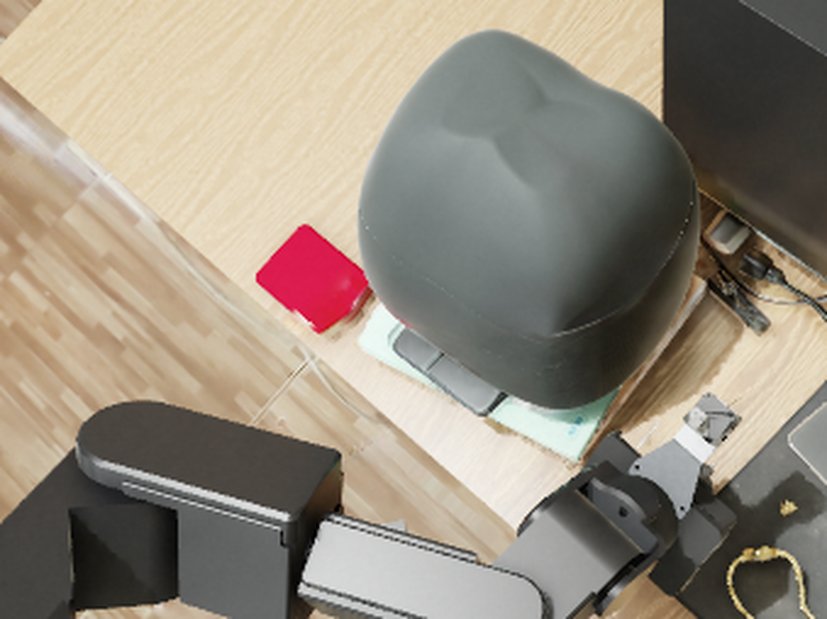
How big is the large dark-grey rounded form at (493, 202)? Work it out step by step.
Real size ≈ 24.6 cm
Edges: (380, 138), (680, 309)
Size in pixels = √((680 − 380)² + (309 − 138)²) = 345 px
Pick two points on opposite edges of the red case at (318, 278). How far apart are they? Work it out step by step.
Real size ≈ 6.6 cm
Edges: (290, 313), (341, 252)
Size in pixels = √((341 − 290)² + (313 − 252)²) = 80 px
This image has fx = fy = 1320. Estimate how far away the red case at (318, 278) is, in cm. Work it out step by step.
Depth = focal length × real size / size in pixels = 1320 × 6.6 / 80 = 108.9 cm
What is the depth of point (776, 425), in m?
0.990
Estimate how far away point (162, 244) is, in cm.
206.4
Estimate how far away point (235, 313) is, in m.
2.000
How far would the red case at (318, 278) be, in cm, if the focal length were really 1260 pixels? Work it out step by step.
Depth = focal length × real size / size in pixels = 1260 × 6.6 / 80 = 104.0 cm
